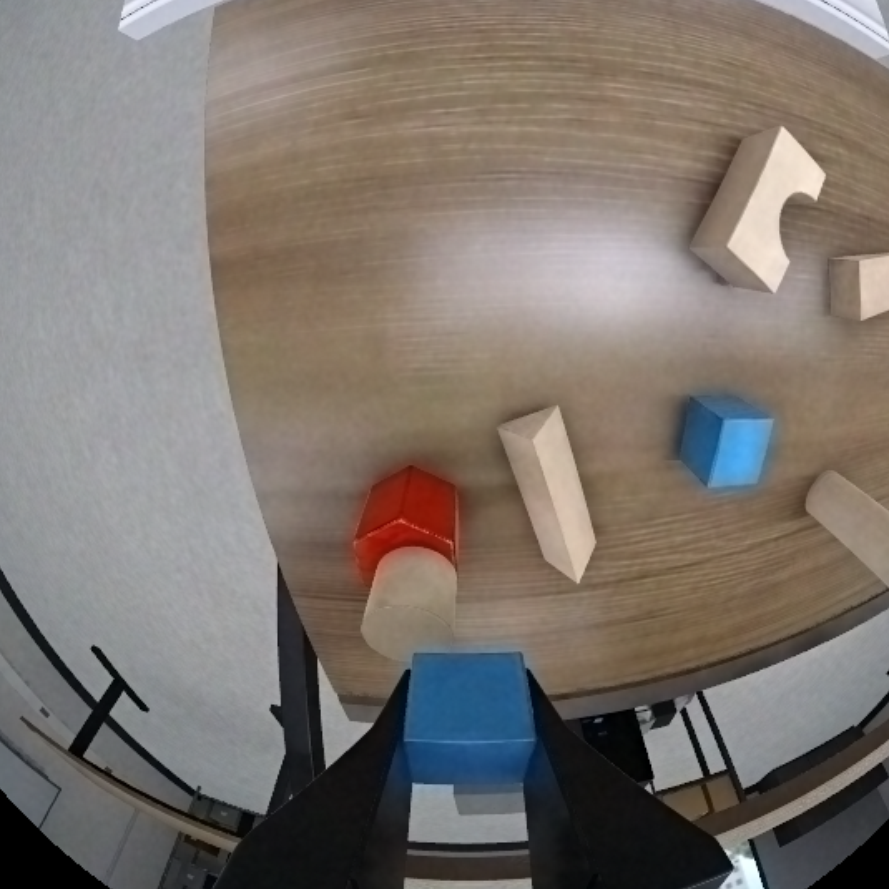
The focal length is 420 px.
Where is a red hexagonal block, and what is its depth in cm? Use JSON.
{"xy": [392, 517], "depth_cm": 13.9}
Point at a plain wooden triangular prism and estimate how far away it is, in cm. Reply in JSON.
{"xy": [544, 471], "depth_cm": 14.9}
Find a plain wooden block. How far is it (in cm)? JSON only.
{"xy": [878, 288], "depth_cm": 12.6}
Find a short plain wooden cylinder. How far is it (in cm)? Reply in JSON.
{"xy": [407, 622], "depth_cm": 11.3}
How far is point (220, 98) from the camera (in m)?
0.127
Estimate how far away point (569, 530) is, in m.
0.162
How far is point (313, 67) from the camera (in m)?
0.124
